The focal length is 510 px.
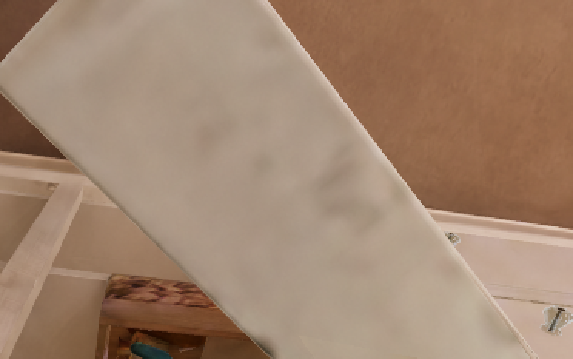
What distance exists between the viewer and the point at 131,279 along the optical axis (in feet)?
2.054

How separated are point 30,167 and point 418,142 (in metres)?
0.777

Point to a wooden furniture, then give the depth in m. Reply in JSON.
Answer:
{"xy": [512, 267], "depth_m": 0.938}

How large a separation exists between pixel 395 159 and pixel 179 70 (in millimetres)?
1089

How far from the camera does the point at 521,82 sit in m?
1.131

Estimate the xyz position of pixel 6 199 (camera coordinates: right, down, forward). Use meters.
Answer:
(-0.513, 0.033, 0.853)

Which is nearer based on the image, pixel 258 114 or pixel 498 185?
pixel 258 114

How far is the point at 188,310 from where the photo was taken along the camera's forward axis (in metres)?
0.587

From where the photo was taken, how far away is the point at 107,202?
0.916m

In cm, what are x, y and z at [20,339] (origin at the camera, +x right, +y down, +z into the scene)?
(-37.1, 22.4, 63.5)

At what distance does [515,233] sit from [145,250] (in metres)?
0.784

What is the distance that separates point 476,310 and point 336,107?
0.031 meters

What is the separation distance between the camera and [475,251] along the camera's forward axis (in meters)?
0.977

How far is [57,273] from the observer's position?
625 millimetres

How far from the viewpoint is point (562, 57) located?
1136 mm

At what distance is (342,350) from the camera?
0.064 meters
